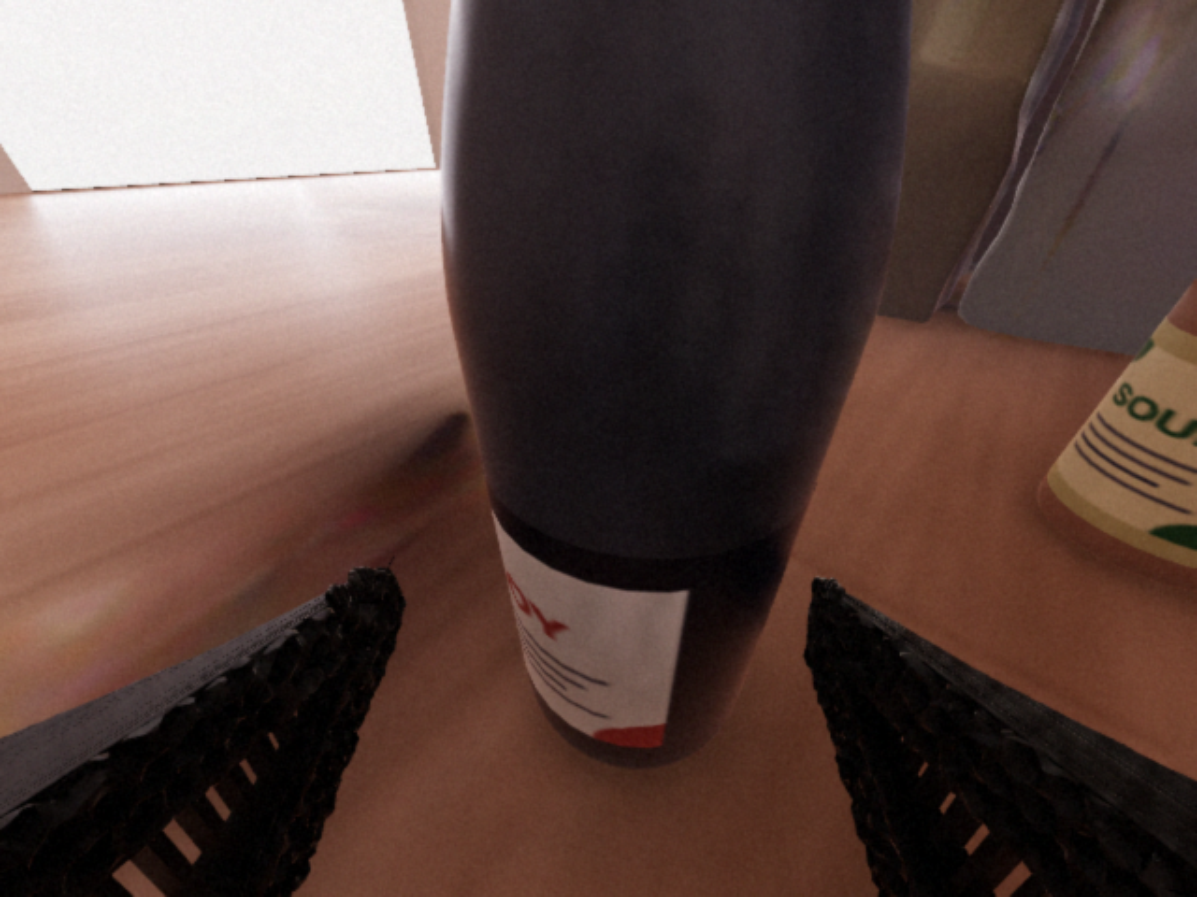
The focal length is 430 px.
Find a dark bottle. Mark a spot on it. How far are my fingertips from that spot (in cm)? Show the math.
Where the fingertips would meet: at (598, 596), depth ~ 9.7 cm
Dark bottle: at (657, 156), depth ~ 3.5 cm
Forward = object depth - fingertip depth = 3.5 - 9.7 = -6.2 cm
Right of the fingertips ~ 0.5 cm
Down from the fingertips ~ -5.7 cm
Total distance = sqrt(forward**2 + right**2 + down**2) = sqrt((-6.2)**2 + 0.5**2 + (-5.7)**2) = 8.4 cm
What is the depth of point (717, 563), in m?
0.061
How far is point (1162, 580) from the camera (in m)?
0.149
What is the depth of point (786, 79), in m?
0.034
